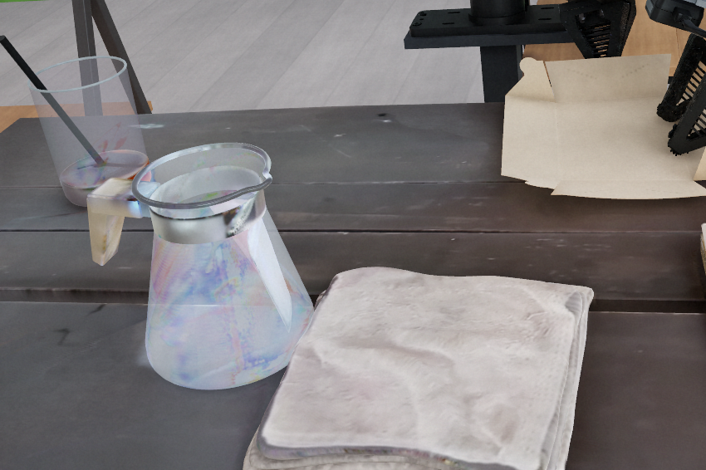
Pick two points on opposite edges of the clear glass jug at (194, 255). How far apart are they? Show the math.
Real span ≈ 15.5 cm
Edges: (165, 155), (233, 387)
Span in pixels = √((233 - 165)² + (387 - 155)²) = 242 px
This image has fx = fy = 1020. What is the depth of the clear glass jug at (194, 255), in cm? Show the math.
Depth = focal length · real span / span in pixels = 1020 · 15.5 / 242 = 65.3 cm
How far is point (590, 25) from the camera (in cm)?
102.2
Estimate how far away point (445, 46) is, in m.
1.16
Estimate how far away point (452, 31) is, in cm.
115.1
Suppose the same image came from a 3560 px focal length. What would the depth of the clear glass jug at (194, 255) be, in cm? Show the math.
Depth = focal length · real span / span in pixels = 3560 · 15.5 / 242 = 228.0 cm
